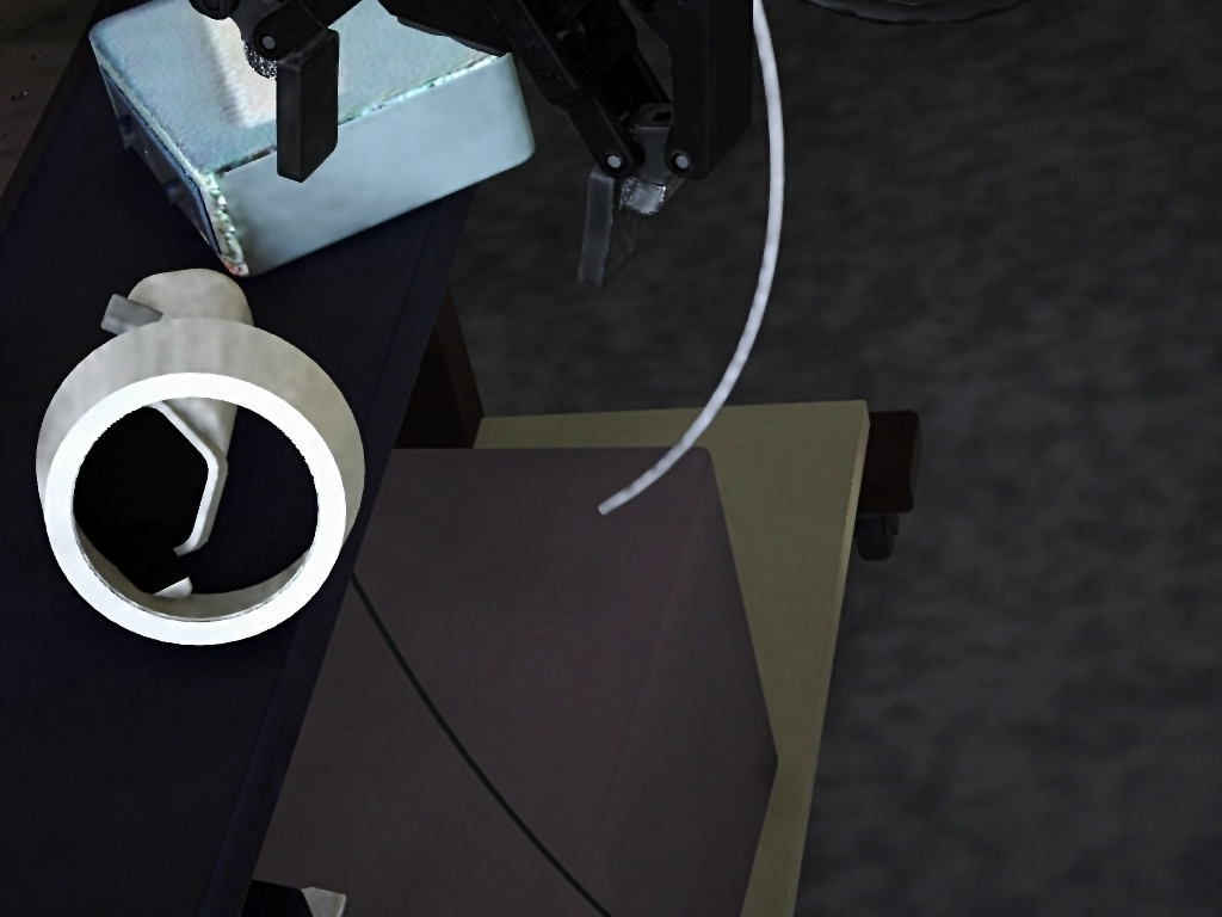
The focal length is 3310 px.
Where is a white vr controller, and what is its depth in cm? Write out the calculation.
Location: (141, 469)
Edges: (111, 620), (278, 336)
Apparent span = sqrt((278 - 111)**2 + (620 - 336)**2) = 329 px
Real span ~ 9.1 cm
Depth = focal length * real span / apparent span = 3310 * 9.1 / 329 = 91.6 cm
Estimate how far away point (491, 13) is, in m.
0.82
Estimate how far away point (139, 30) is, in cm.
112.8
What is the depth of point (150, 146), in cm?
110.7
